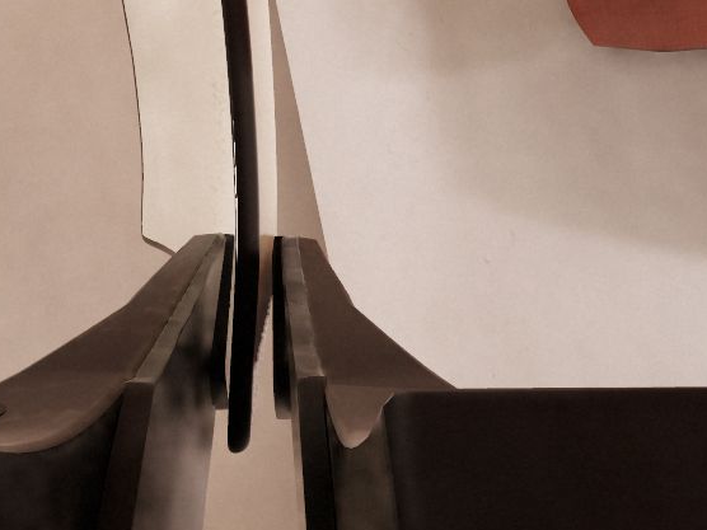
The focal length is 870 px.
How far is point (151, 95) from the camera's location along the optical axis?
0.308 m

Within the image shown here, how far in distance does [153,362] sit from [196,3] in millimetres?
137

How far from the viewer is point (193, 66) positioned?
0.233 m

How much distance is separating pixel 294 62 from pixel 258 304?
39.5 centimetres

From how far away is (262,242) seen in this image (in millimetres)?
130

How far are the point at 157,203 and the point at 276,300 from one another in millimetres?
190

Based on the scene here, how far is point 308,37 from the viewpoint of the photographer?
0.469 m

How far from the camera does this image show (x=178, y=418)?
0.100 metres

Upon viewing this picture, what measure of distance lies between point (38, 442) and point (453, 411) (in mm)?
36

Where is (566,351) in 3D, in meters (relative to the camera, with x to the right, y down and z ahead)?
(0.069, 0.028, 0.291)

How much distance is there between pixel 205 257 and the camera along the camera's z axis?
0.130 metres

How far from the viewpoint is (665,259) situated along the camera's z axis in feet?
0.756

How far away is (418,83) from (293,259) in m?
0.232

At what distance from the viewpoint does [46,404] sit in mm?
75

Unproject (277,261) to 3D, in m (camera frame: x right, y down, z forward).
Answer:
(-0.012, -0.001, 0.141)

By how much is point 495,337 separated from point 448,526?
1.023ft

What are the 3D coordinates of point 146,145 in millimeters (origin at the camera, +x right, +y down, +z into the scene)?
(-77, -45, 321)

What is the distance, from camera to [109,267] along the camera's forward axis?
526mm
